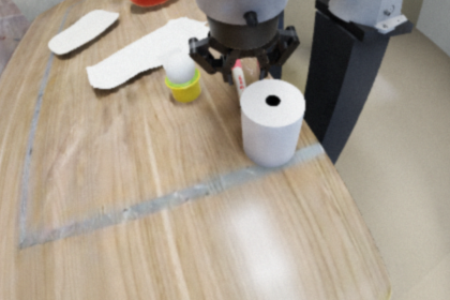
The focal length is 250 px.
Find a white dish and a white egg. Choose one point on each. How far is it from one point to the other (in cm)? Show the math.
White dish: pixel (59, 44), depth ≈ 63.0 cm
White egg: pixel (179, 63), depth ≈ 32.6 cm
Difference in the image plane ≈ 44.2 cm
Depth difference = 63.0 - 32.6 = 30.4 cm
Total distance = √(difference in the image plane² + depth difference²) = √(44.2² + 30.4²) = 53.6 cm
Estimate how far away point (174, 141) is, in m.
0.344
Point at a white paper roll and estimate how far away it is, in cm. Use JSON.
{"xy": [266, 140], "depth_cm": 24.9}
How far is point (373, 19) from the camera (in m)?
0.362
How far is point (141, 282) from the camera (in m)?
0.248
